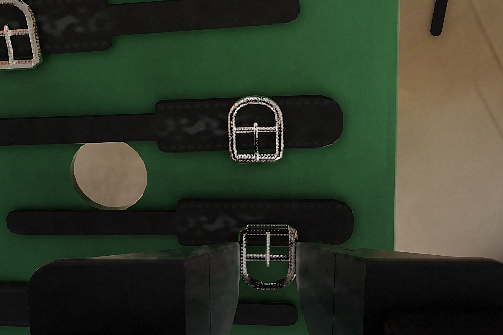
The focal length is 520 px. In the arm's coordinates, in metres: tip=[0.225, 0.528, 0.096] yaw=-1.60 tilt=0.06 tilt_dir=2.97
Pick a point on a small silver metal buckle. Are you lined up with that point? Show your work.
Small silver metal buckle: pixel (231, 118)
Spot straight below the gripper: (268, 225)
Gap right in the picture ≈ -0.013 m
Gap up in the picture ≈ 0.041 m
Picture right, in the arm's axes = (cos(yaw), sin(yaw)) = (cos(-1.60), sin(-1.60)) = (-0.029, -1.000)
Picture up, in the arm's axes = (-sin(yaw), cos(yaw)) = (1.000, -0.029)
Move = gap right × picture right + gap up × picture up = -0.013 × (-0.029, -1.000) + 0.041 × (1.000, -0.029) = (0.041, 0.012) m
New position = tip + move = (0.225, 0.528) + (0.041, 0.012) = (0.266, 0.540) m
Length of the move = √(0.041² + 0.012²) = 0.043 m
Lined up (within 0.02 m)? 0.043 ≥ 0.02, so no
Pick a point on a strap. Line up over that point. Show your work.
Strap: pixel (188, 131)
Spot straight below the gripper: (268, 225)
Gap right in the picture ≈ -0.028 m
Gap up in the picture ≈ 0.035 m
Picture right, in the arm's axes = (cos(yaw), sin(yaw)) = (cos(-1.60), sin(-1.60)) = (-0.029, -1.000)
Picture up, in the arm's axes = (-sin(yaw), cos(yaw)) = (1.000, -0.029)
Move = gap right × picture right + gap up × picture up = -0.028 × (-0.029, -1.000) + 0.035 × (1.000, -0.029) = (0.036, 0.027) m
New position = tip + move = (0.225, 0.528) + (0.036, 0.027) = (0.261, 0.555) m
Length of the move = √(0.036² + 0.027²) = 0.045 m
Already lined up (within 0.02 m)? 0.045 ≥ 0.02, so no
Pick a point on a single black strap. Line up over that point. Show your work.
Single black strap: pixel (440, 19)
Spot straight below the gripper: (268, 225)
Gap right in the picture ≈ 0.147 m
Gap up in the picture ≈ 0.066 m
Picture right, in the arm's axes = (cos(yaw), sin(yaw)) = (cos(-1.60), sin(-1.60)) = (-0.029, -1.000)
Picture up, in the arm's axes = (-sin(yaw), cos(yaw)) = (1.000, -0.029)
Move = gap right × picture right + gap up × picture up = 0.147 × (-0.029, -1.000) + 0.066 × (1.000, -0.029) = (0.062, -0.149) m
New position = tip + move = (0.225, 0.528) + (0.062, -0.149) = (0.287, 0.379) m
Length of the move = √(0.062² + (-0.149)²) = 0.161 m
Already lined up (within 0.02 m)? 0.161 ≥ 0.02, so no
